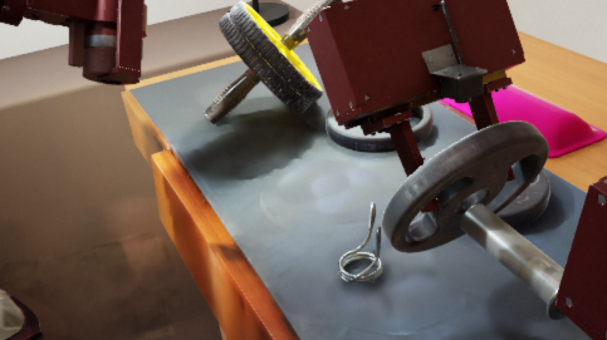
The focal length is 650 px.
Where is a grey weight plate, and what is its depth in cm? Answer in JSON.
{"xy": [480, 168], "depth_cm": 47.9}
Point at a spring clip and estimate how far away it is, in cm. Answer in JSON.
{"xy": [352, 254], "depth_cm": 64.9}
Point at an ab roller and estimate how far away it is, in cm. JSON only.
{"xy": [290, 89], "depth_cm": 85.4}
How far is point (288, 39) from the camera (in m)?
0.890
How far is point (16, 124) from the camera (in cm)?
115.0
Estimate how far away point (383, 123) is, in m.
0.488
